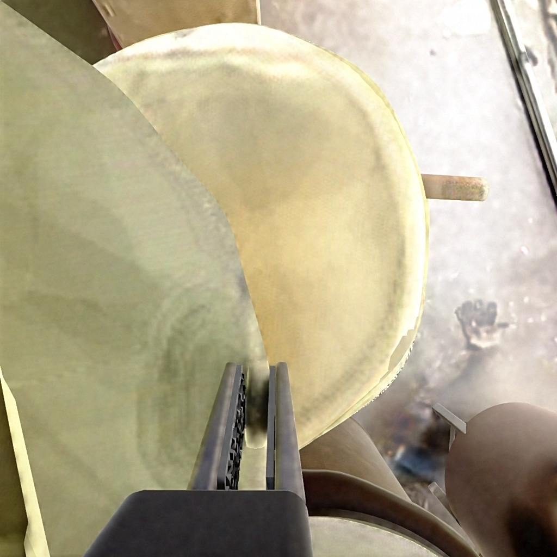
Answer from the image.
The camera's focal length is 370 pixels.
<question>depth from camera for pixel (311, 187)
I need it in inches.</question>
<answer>12.8 inches</answer>
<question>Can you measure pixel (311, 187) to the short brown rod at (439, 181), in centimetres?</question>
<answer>12.2 centimetres</answer>
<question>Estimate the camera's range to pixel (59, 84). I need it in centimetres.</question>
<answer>15.0 centimetres</answer>
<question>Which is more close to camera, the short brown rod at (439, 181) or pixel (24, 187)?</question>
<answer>pixel (24, 187)</answer>
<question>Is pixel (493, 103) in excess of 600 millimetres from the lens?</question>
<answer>yep</answer>
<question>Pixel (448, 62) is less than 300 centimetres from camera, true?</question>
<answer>yep</answer>
